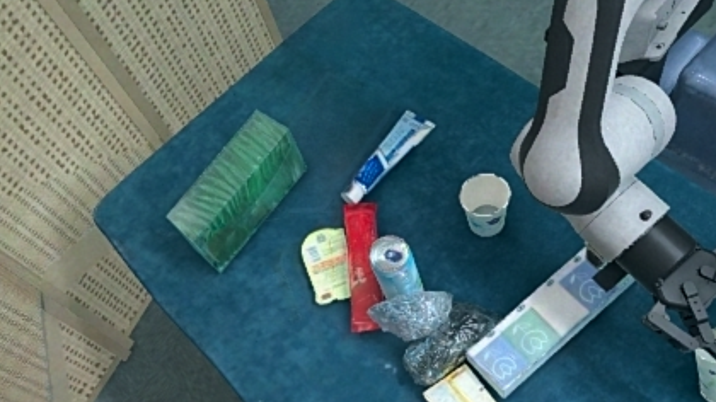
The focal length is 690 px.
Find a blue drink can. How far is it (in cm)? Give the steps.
Pixel: (386, 258)
Endpoints: (375, 273), (414, 260)
Size in pixels = sqrt((414 - 375)^2 + (273 - 260)^2) = 41 px
True size ≈ 5.6 cm
Depth = focal length * true size / size in pixels = 690 * 5.6 / 41 = 94.2 cm
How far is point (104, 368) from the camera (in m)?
1.94
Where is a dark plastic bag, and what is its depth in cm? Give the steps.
Pixel: (447, 326)
Endpoints: (418, 291), (465, 359)
Size in pixels = sqrt((465 - 418)^2 + (359 - 291)^2) = 83 px
True size ≈ 11.7 cm
Depth = focal length * true size / size in pixels = 690 * 11.7 / 83 = 97.3 cm
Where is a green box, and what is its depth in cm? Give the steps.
Pixel: (224, 217)
Endpoints: (192, 245), (289, 131)
Size in pixels = sqrt((289 - 192)^2 + (245 - 131)^2) = 150 px
True size ≈ 24.0 cm
Depth = focal length * true size / size in pixels = 690 * 24.0 / 150 = 110.4 cm
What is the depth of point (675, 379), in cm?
90.2
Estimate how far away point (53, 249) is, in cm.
163.6
